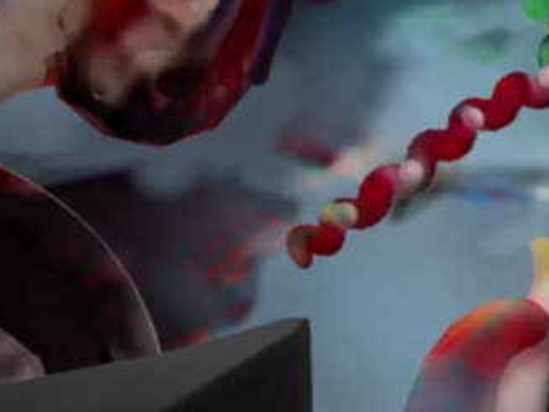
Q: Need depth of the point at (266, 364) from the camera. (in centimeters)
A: 8.4 centimeters
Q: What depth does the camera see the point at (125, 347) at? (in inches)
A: 8.2 inches
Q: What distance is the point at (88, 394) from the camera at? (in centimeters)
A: 6.2 centimeters
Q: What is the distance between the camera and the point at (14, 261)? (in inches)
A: 9.1 inches
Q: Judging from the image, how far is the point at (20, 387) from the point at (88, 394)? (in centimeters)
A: 0.5 centimeters
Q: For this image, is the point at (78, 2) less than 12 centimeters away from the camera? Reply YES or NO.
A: NO
